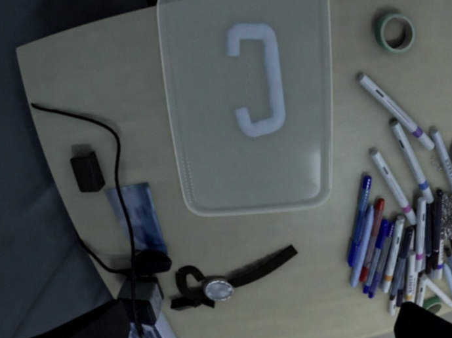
How far is the black pen at (438, 212) beyond where the jaws currently end, along the gripper axis? Measure in millimeters. 267
How far must you still advance to be level with the translucent box lid at (278, 56)? Measure in millimeters. 259
Is the black pen at (438, 212) located on the left relative to the gripper in this image? (yes/no) No.
